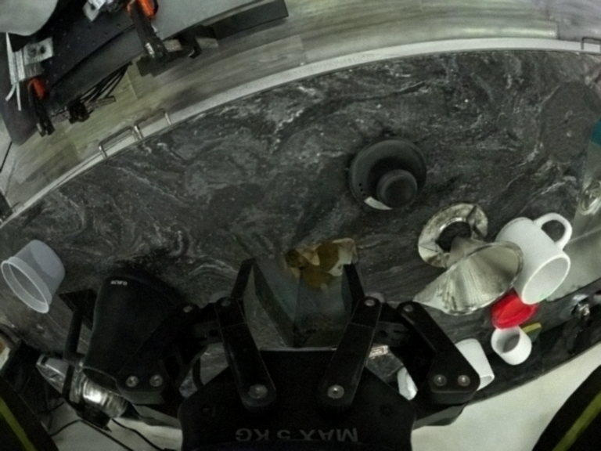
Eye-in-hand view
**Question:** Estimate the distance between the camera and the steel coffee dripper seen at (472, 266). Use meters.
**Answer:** The steel coffee dripper seen at (472, 266) sits 0.298m from the camera.

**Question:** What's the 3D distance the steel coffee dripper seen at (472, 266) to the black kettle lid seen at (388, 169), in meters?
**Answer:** Going straight from the steel coffee dripper seen at (472, 266) to the black kettle lid seen at (388, 169) covers 0.166m.

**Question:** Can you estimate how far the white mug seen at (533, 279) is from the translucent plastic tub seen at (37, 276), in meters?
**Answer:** From the translucent plastic tub seen at (37, 276) to the white mug seen at (533, 279) it is 0.725m.

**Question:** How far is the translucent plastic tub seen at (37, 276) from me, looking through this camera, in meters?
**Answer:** The range from the camera to the translucent plastic tub seen at (37, 276) is 0.304m.

